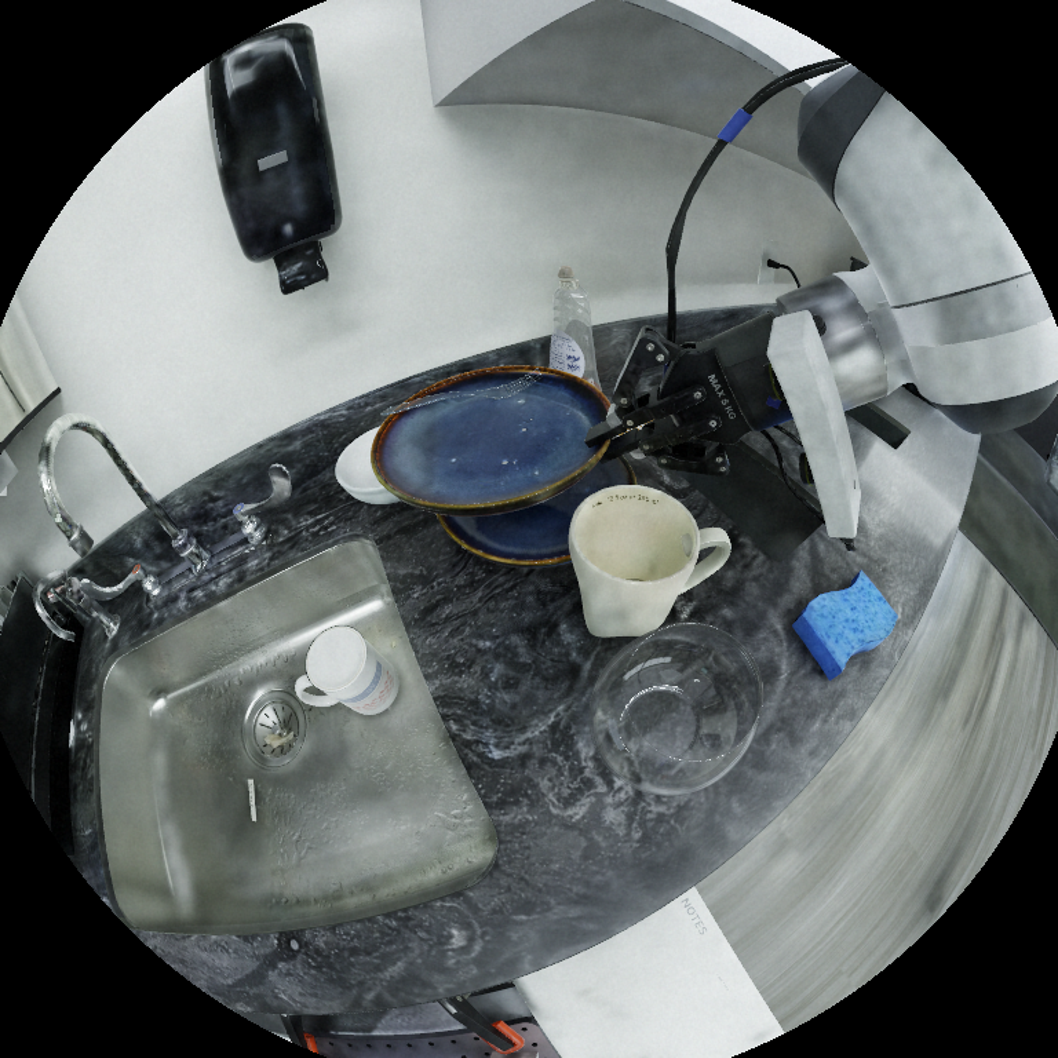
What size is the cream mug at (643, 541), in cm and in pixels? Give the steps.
Physical size ~ 10.4 cm
Edge pixels: (582, 600), (683, 504)
Size in pixels = sqrt((683 - 582)**2 + (600 - 504)**2) = 139 px
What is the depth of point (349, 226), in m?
0.32
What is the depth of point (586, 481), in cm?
44.5
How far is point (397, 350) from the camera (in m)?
0.45
